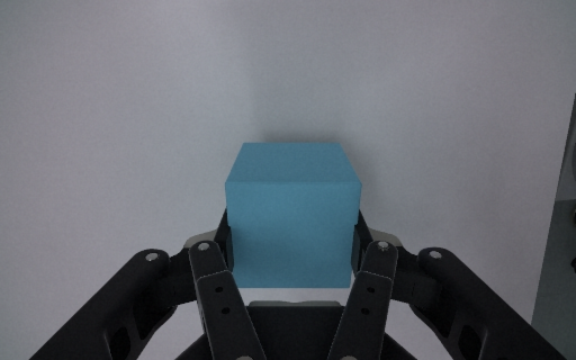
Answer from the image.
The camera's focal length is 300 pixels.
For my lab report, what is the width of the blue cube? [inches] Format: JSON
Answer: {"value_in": 2.3}
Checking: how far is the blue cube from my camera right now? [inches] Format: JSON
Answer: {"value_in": 5.4}
